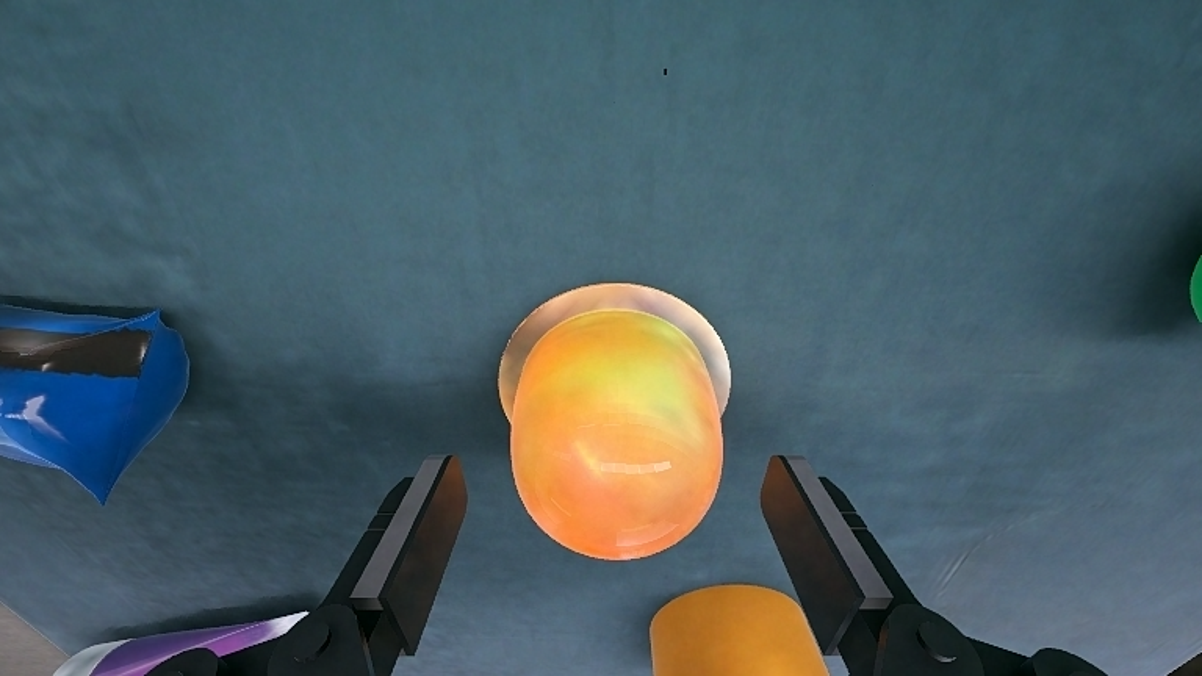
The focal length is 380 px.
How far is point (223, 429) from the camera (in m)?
0.15
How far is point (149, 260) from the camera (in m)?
0.12
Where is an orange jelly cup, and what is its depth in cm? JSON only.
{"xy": [640, 387], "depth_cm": 9.5}
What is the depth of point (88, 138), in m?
0.10
